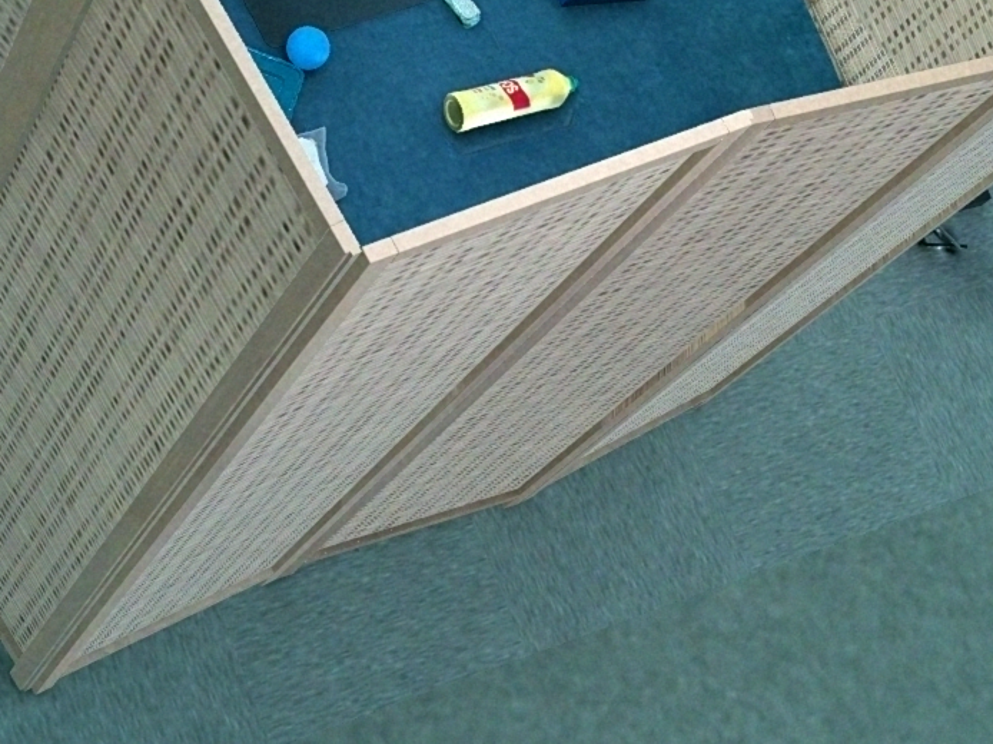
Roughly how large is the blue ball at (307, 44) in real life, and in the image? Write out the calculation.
True size ≈ 6.2 cm
Opposite edges: (307, 27), (307, 70)
Size in the image = 70 - 27 = 43 px
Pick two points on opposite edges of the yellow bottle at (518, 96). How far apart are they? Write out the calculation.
True size ≈ 20.0 cm
Opposite edges: (445, 115), (567, 84)
Size in the image = sqrt((567 - 445)^2 + (115 - 84)^2) = 126 px
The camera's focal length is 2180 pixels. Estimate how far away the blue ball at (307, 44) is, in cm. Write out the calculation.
Depth = focal length * true size / size in the image = 2180 * 6.2 / 43 = 314.3 cm
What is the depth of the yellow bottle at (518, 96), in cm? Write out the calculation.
Depth = focal length * true size / size in the image = 2180 * 20.0 / 126 = 346.0 cm
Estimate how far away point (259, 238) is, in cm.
218.7
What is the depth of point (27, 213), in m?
2.659
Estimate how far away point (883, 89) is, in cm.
236.4
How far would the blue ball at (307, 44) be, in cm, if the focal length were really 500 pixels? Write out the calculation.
Depth = focal length * true size / size in the image = 500 * 6.2 / 43 = 72.1 cm
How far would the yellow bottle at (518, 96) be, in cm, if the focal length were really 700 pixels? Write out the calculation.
Depth = focal length * true size / size in the image = 700 * 20.0 / 126 = 111.1 cm
